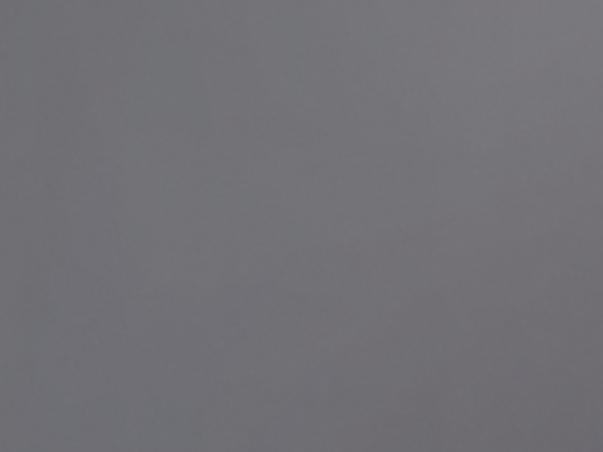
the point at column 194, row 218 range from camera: 11.5 centimeters
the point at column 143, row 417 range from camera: 11.4 centimeters
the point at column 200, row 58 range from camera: 11.6 centimeters
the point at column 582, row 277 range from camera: 10.9 centimeters
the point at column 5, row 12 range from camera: 12.0 centimeters
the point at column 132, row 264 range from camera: 11.6 centimeters
